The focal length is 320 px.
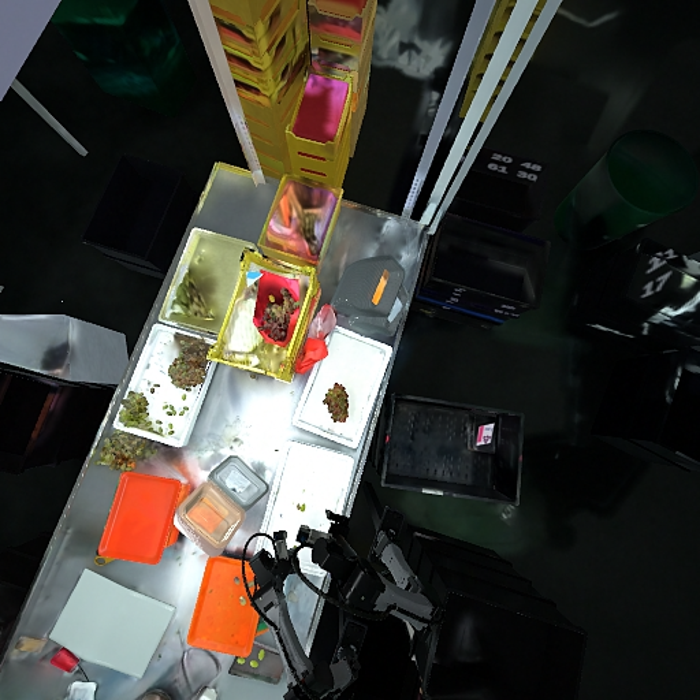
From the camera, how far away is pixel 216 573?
1193mm

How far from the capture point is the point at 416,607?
30.97 inches

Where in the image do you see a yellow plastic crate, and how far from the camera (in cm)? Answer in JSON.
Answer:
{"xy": [248, 257], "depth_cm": 129.1}

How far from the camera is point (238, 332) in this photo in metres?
1.273

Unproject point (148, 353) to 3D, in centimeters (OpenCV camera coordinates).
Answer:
(-86.7, 1.5, 138.4)

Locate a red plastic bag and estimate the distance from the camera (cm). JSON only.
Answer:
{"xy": [312, 354], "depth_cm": 131.8}

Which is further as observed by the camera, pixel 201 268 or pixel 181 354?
pixel 201 268

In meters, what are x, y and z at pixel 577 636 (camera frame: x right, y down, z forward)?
(0.938, 1.181, 1.328)

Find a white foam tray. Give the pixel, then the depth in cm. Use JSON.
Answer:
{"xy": [350, 365], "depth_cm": 144.3}

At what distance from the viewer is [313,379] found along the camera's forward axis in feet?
4.592

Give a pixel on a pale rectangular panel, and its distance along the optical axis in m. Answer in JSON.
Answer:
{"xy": [119, 643], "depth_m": 1.229}

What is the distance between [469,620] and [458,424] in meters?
0.866

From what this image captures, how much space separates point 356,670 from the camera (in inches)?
41.99

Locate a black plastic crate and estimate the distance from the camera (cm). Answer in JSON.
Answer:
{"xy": [416, 435], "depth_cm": 159.8}

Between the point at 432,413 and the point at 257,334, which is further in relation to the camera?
the point at 432,413

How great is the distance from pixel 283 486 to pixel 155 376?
728 mm

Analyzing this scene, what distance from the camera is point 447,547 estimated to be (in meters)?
1.826

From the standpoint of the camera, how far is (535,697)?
4.617ft

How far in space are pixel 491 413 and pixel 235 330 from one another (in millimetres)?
1240

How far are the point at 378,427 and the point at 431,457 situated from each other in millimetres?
329

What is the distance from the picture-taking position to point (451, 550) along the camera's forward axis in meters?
1.801
